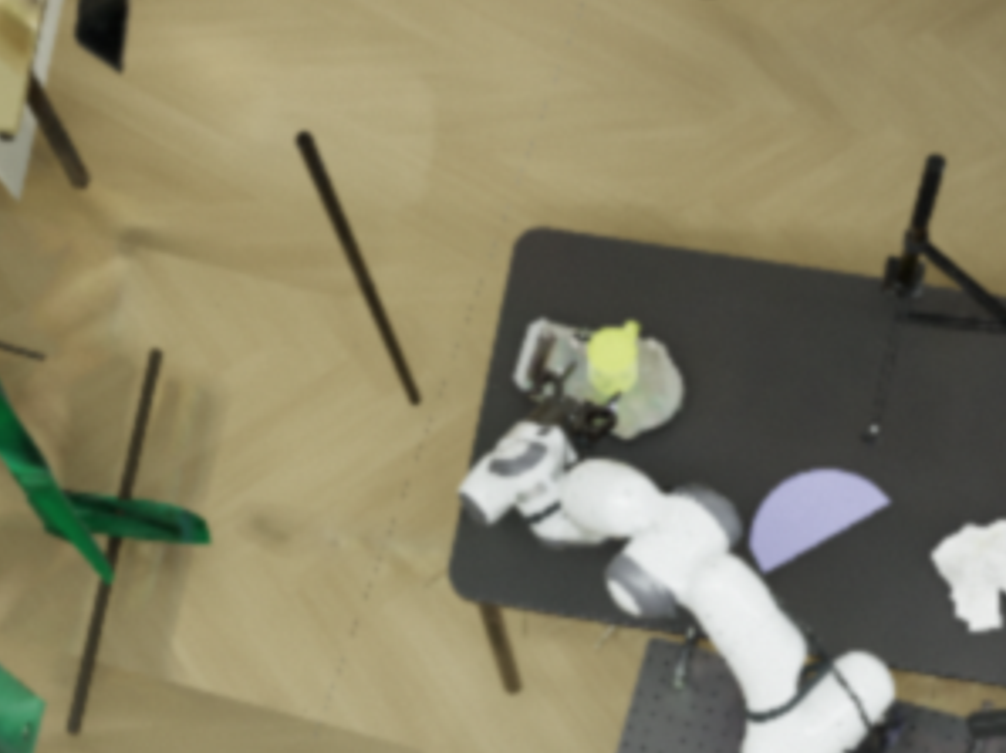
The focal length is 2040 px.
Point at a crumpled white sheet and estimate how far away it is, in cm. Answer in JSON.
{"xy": [980, 555], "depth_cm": 341.7}
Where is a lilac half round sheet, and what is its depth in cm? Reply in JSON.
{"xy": [805, 514], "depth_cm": 347.9}
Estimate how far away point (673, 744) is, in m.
3.36
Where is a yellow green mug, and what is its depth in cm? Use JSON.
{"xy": [612, 373], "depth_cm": 343.3}
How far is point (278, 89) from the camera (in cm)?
453.0
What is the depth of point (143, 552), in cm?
423.7
